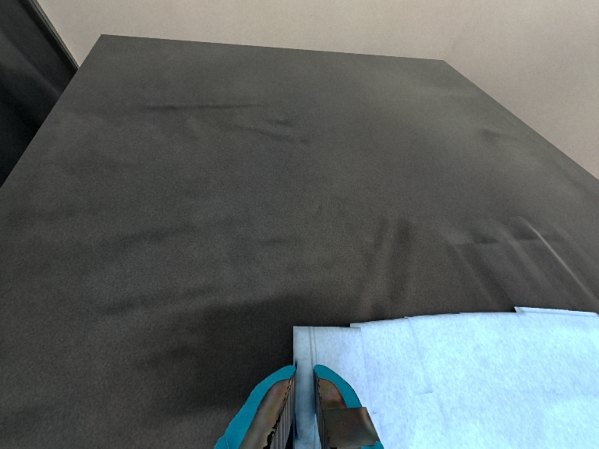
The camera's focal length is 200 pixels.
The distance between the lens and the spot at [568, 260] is 32.4 cm.
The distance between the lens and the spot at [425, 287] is 26.4 cm.
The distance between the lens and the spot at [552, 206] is 39.2 cm.
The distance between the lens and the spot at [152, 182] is 28.7 cm.
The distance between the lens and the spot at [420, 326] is 23.1 cm.
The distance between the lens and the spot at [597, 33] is 44.7 cm.
